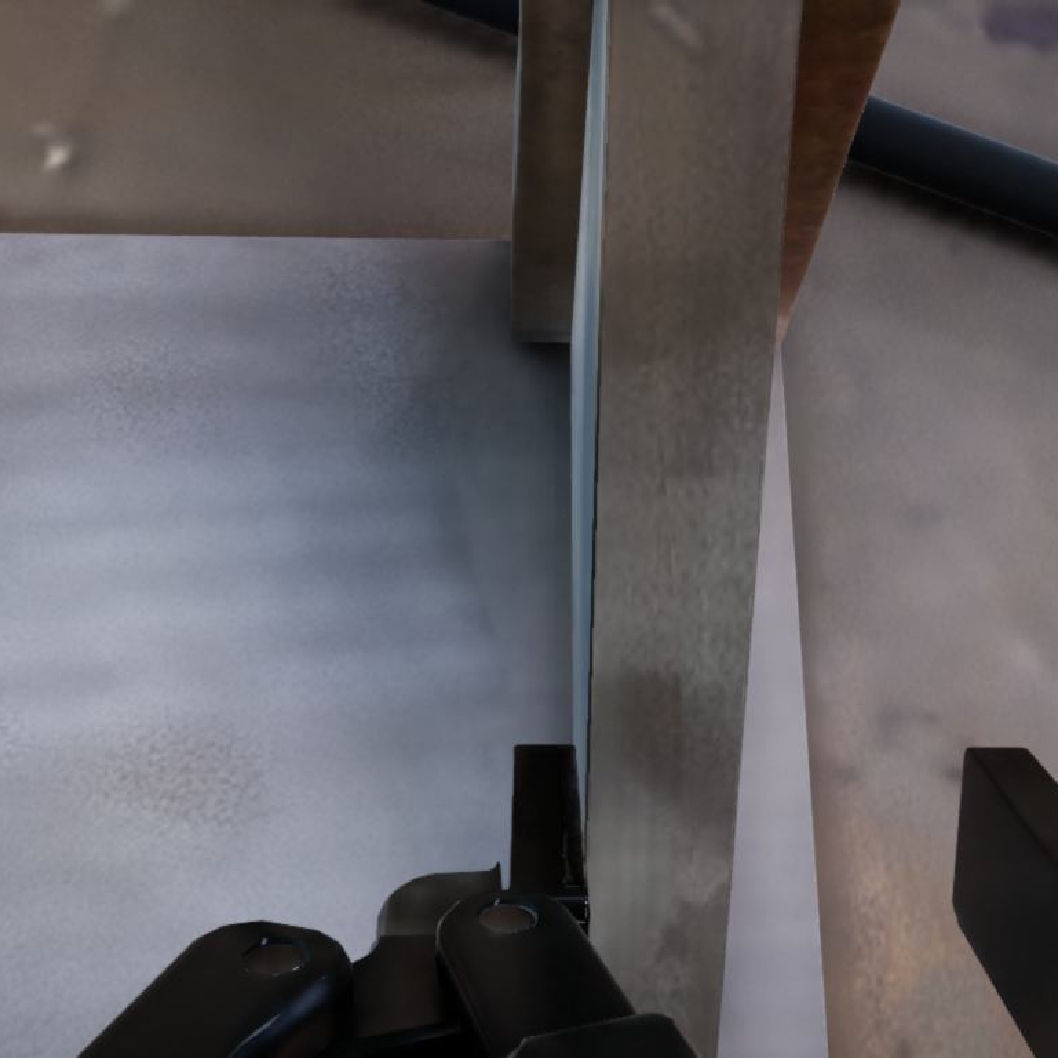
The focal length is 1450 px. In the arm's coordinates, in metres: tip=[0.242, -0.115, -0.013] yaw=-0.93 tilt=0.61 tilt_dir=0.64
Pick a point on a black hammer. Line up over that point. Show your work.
Black hammer: at (894, 132)
Where the gripper would land: (715, 870)
Error right in the image ≈ 0.049 m
Error up in the image ≈ 0.157 m
Image right, in the arm's axes = (cos(yaw), sin(yaw)) = (cos(-0.93), sin(-0.93)) = (0.598, -0.802)
Image up, in the arm's axes = (-sin(yaw), cos(yaw)) = (0.802, 0.598)
Move = error right · image right + error up · image up = 0.049 · (0.598, -0.802) + 0.157 · (0.802, 0.598) = (0.155, 0.055) m
Goal = tip + move = (0.242, -0.115) + (0.155, 0.055) = (0.397, -0.060) m
Length of the move = √(0.155² + 0.055²) = 0.164 m
Lined up to begin with (within 0.02 m)? 0.164 ≥ 0.02, so no
